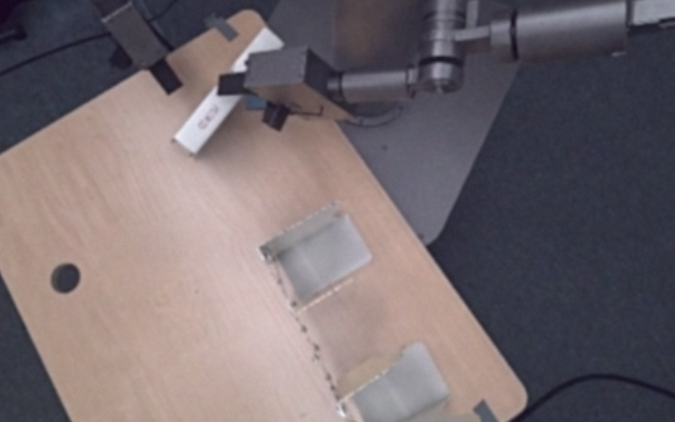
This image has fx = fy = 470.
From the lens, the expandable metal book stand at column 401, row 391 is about 72.7 centimeters away.
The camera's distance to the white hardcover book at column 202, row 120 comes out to 63.8 centimeters.
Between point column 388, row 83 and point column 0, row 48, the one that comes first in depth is point column 388, row 83.
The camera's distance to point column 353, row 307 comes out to 74.6 centimeters.
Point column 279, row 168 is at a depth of 78.0 centimeters.
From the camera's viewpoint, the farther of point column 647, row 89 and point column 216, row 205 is point column 647, row 89.
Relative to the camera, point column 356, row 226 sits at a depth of 76.8 centimeters.
